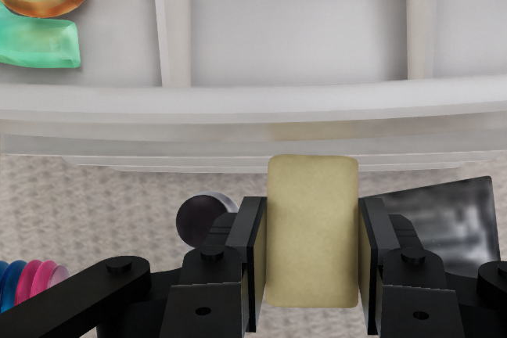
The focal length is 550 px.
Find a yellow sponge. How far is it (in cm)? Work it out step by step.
Pixel: (300, 250)
Edge pixels: (311, 154), (311, 307)
Span in pixels = 307 − 154 = 153 px
Actual span ≈ 4.1 cm
Depth = focal length × actual span ÷ span in pixels = 550 × 4.1 ÷ 153 = 14.7 cm
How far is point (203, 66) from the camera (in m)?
0.144
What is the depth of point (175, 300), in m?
0.090
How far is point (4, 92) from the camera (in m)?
0.123
